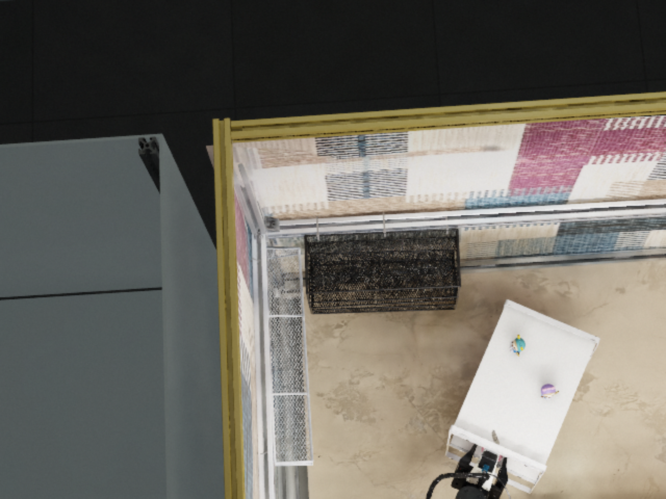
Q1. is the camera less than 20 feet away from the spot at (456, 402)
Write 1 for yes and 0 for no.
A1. 1

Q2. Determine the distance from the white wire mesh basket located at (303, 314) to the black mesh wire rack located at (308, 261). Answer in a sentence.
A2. The real-world distance between the white wire mesh basket located at (303, 314) and the black mesh wire rack located at (308, 261) is approximately 0.4 feet.

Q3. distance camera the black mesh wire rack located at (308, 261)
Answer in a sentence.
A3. The range from the camera to the black mesh wire rack located at (308, 261) is 10.2 feet.

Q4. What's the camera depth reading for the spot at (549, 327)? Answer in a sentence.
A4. The distance between the lens and the spot at (549, 327) is 10.0 feet.

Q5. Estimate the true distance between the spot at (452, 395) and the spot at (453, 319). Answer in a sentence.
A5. The Euclidean distance from the spot at (452, 395) to the spot at (453, 319) measures 0.6 feet.

